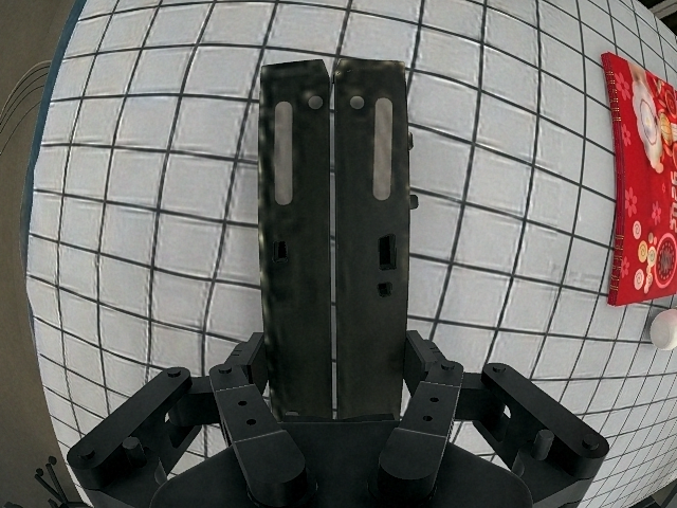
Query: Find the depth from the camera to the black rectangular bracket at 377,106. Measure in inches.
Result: 4.8
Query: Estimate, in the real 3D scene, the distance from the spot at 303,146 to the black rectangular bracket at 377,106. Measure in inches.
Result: 1.4
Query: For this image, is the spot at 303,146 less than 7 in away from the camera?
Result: yes
